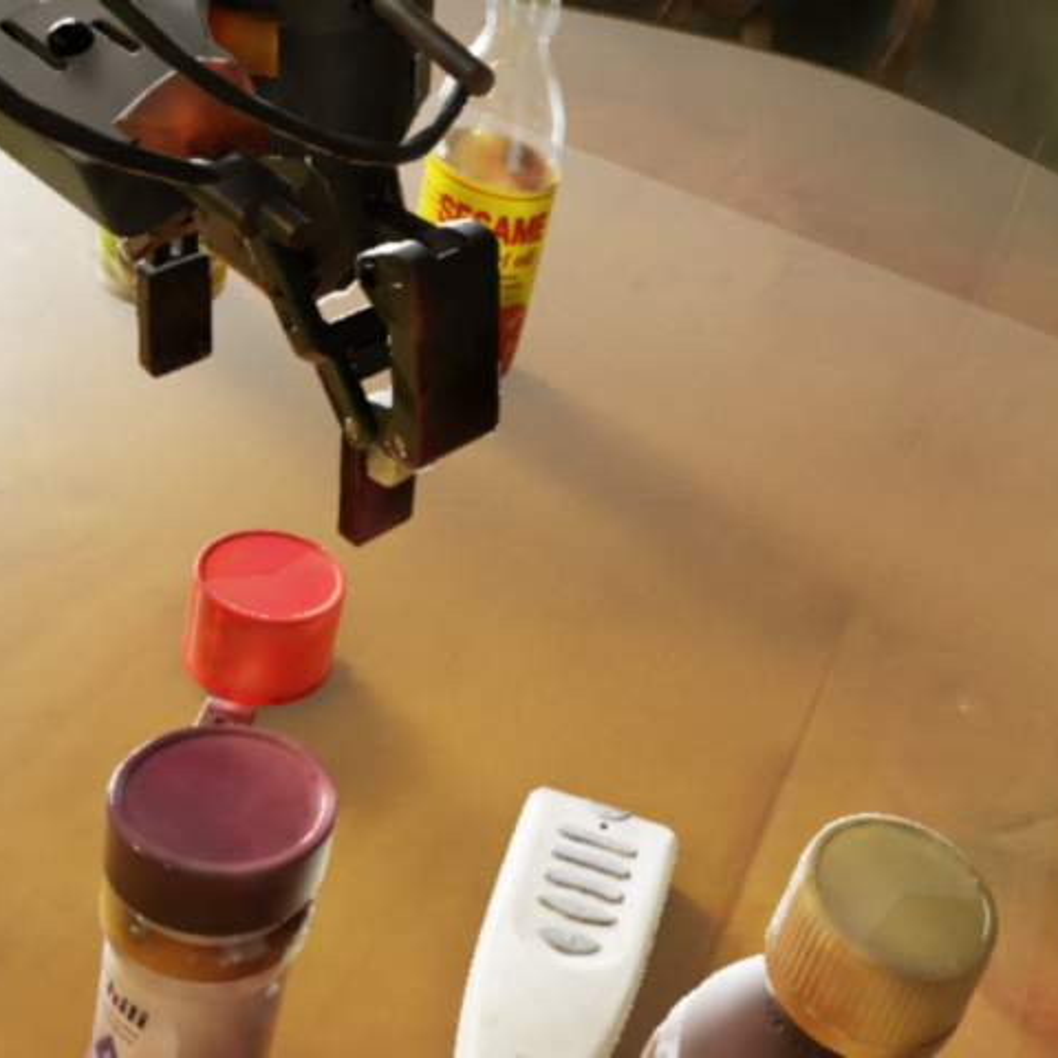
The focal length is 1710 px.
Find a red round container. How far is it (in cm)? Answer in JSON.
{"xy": [272, 607], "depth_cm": 55.1}
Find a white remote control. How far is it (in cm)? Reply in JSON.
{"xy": [554, 876], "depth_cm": 50.6}
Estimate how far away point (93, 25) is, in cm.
32.1
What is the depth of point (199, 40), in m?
0.32
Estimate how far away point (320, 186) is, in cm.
40.8
